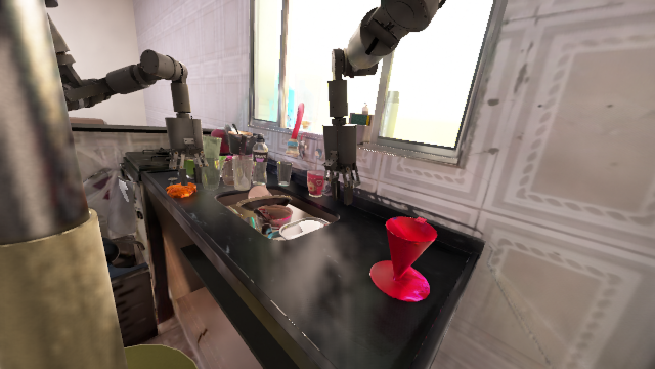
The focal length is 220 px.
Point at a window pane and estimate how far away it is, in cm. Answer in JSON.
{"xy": [268, 17], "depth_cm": 117.3}
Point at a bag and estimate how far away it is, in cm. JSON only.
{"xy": [101, 178], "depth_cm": 122.0}
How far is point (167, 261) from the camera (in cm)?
118.3
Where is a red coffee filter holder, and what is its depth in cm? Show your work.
Location: (406, 284)
Opposite edges: (397, 299), (408, 217)
Span in the image = √((408 - 397)² + (299 - 217)²) = 83 px
Real span ≈ 17.6 cm
Distance = focal length × real span / span in the image = 220 × 17.6 / 83 = 46.7 cm
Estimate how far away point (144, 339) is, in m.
1.13
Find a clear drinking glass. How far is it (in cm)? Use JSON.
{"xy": [247, 168], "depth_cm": 91.5}
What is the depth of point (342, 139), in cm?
54.1
